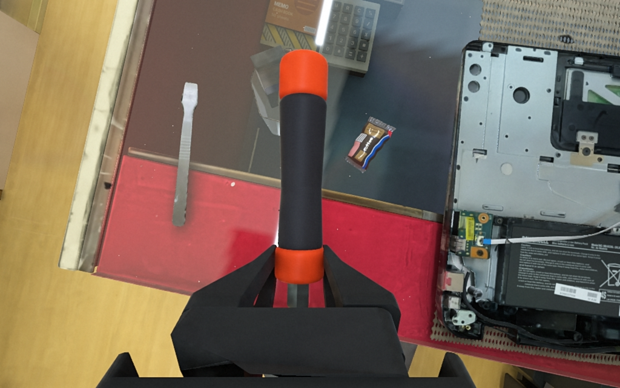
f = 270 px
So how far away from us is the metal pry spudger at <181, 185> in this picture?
22.8 cm
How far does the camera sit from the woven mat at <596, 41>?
23.3 cm
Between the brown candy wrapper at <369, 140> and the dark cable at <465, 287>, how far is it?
14.1 cm
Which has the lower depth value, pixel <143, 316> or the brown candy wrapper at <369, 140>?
the brown candy wrapper at <369, 140>
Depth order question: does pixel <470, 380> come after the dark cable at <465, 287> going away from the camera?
no
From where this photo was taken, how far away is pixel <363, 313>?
8.9 cm
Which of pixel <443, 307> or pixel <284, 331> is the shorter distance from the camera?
pixel <284, 331>
